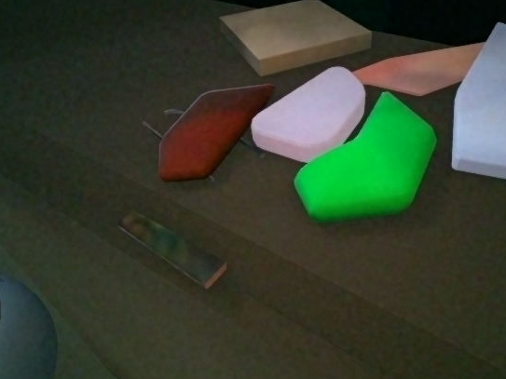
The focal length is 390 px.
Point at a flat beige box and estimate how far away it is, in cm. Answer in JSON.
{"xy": [340, 35], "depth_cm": 25.0}
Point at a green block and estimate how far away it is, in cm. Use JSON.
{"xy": [370, 172], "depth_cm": 14.3}
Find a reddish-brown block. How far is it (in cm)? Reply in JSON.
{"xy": [199, 139], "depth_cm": 17.3}
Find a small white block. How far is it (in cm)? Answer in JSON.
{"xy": [315, 132], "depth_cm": 17.2}
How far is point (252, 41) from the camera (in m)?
0.249
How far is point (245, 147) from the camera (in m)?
0.185
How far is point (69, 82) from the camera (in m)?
0.242
